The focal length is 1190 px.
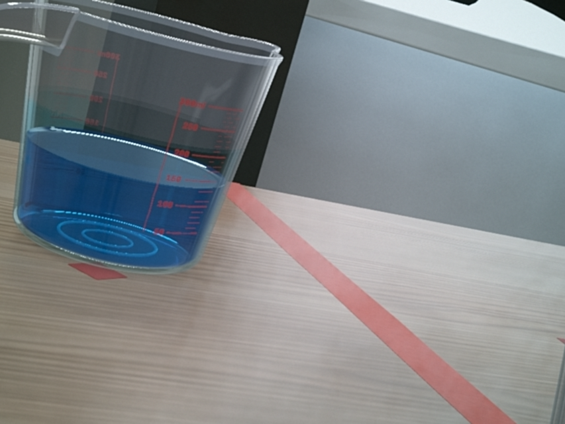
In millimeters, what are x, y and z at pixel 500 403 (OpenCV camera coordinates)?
(73, 64, 397)

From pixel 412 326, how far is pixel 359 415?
116mm

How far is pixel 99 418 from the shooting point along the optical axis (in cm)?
29.9

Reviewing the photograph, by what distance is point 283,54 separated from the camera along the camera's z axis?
0.709 m

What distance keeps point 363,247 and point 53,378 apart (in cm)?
28.2

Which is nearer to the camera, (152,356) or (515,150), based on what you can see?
(152,356)

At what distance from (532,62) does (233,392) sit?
148.1 cm

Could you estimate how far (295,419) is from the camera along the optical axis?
333mm

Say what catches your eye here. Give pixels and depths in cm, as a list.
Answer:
- clear measuring cup (85,190): 40.9 cm

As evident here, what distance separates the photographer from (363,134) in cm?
194.2

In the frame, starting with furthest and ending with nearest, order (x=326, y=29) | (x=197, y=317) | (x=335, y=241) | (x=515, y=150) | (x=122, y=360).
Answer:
1. (x=326, y=29)
2. (x=515, y=150)
3. (x=335, y=241)
4. (x=197, y=317)
5. (x=122, y=360)

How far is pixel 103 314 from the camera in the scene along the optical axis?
0.378 metres

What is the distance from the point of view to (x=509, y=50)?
69.52 inches

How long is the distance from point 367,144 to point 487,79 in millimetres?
229

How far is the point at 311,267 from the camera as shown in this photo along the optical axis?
50.9cm

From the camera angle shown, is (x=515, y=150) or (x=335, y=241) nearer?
(x=335, y=241)

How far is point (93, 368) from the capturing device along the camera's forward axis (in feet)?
1.085

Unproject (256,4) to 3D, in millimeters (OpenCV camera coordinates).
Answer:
(-15, -120, 692)
